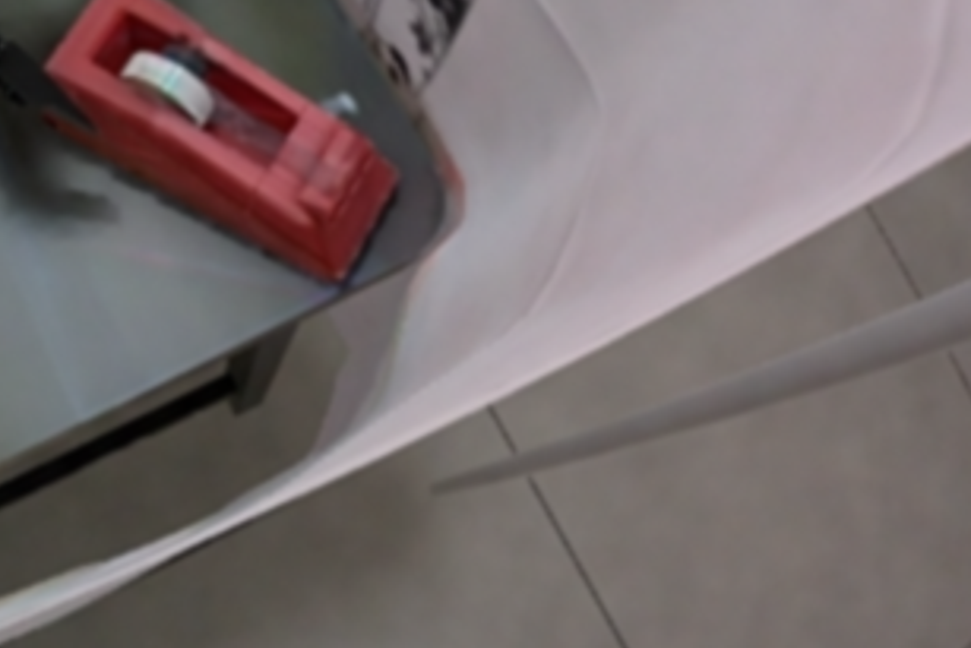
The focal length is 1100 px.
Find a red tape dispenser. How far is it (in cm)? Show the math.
Location: (210, 115)
Edge pixels: (66, 37), (377, 214)
Size in the image = √((377 - 66)² + (214 - 37)²) = 358 px
Real size ≈ 16.2 cm
Depth = focal length · real size / size in the image = 1100 · 16.2 / 358 = 49.8 cm
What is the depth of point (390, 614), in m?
1.162
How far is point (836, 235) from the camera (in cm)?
139.9
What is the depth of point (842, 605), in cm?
123.7
